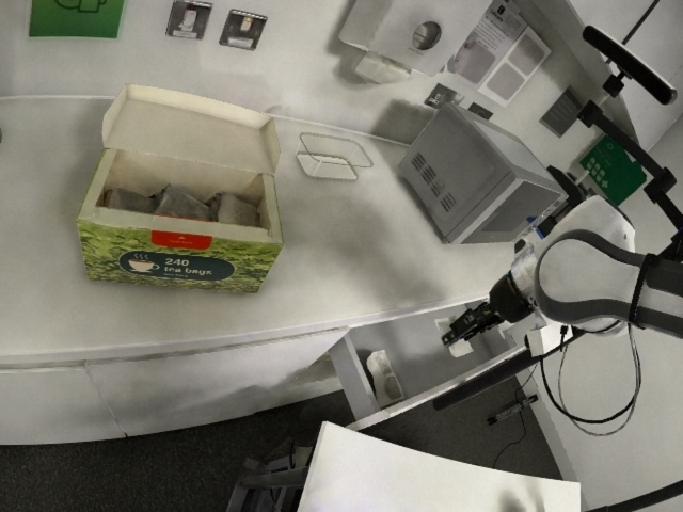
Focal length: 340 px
Estimate the distance from the camera to the clear food box at (x=336, y=149).
A. 51 cm
B. 82 cm
C. 32 cm

B

Which one is less deep in the scene, pixel (x=19, y=137) or the grey microwave at (x=481, y=178)?
A. the grey microwave at (x=481, y=178)
B. pixel (x=19, y=137)

B

Is pixel (x=366, y=102) nearer to the camera than pixel (x=61, y=264), or the other way round?
A. pixel (x=366, y=102)
B. pixel (x=61, y=264)

B

So is pixel (x=550, y=322) further from the camera than 60 cm, would you say?
A. No
B. Yes

A

nearer the camera? pixel (x=424, y=409) or pixel (x=37, y=57)
A. pixel (x=424, y=409)
B. pixel (x=37, y=57)

B

